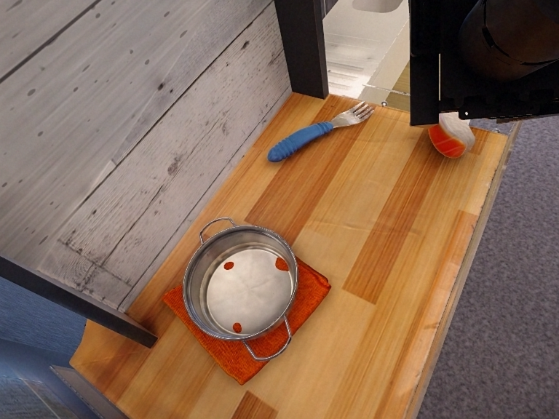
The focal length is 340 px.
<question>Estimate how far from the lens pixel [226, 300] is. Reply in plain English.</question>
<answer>Pixel [226, 300] sits 30.5 cm from the camera.</answer>
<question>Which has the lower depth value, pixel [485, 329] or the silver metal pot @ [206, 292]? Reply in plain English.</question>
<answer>For pixel [485, 329] versus the silver metal pot @ [206, 292], closer to the camera is the silver metal pot @ [206, 292].</answer>
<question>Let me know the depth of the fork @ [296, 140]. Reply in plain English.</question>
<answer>The fork @ [296, 140] has a depth from the camera of 37.8 cm.</answer>
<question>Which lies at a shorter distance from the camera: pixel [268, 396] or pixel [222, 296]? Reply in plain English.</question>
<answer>The nearer to the camera, of pixel [268, 396] and pixel [222, 296], is pixel [268, 396].</answer>
